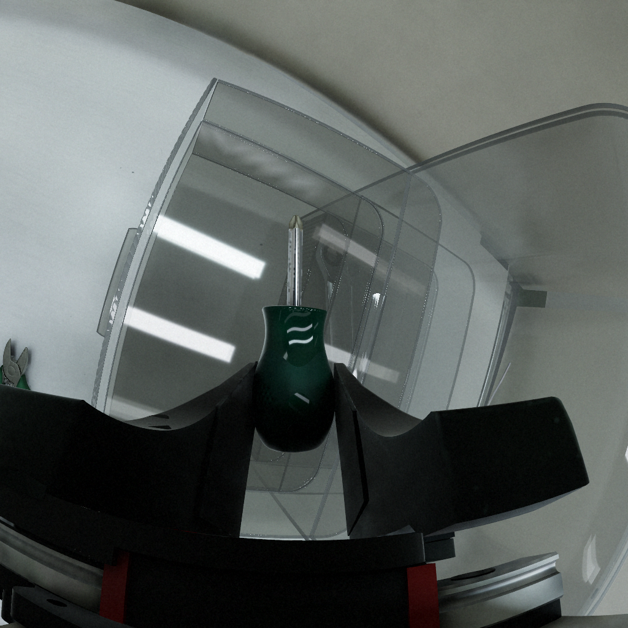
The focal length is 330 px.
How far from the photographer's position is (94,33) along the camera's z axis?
0.21 metres

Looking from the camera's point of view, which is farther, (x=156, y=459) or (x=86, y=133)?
(x=86, y=133)

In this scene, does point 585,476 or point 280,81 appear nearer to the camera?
point 585,476

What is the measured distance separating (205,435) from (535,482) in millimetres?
72

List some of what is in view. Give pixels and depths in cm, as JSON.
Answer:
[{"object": "green screwdriver", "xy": [291, 338], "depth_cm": 12.2}]

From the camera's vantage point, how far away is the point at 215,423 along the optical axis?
8.1cm

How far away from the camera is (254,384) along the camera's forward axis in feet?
0.41

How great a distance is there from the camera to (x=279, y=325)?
0.398 feet

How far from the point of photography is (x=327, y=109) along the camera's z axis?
1.162ft

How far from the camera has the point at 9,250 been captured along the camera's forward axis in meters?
0.20

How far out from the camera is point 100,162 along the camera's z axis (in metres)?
0.24

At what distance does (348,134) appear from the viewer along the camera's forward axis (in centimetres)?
37.0

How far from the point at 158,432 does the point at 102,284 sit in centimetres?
26.6

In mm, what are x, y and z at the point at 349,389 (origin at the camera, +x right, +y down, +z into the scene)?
(11, 24, 102)

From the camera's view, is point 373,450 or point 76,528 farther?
point 373,450

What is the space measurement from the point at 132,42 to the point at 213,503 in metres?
0.43

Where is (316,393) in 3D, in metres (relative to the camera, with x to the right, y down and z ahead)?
(0.001, 0.029, 0.118)

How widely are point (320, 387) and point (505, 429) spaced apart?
9.2 centimetres
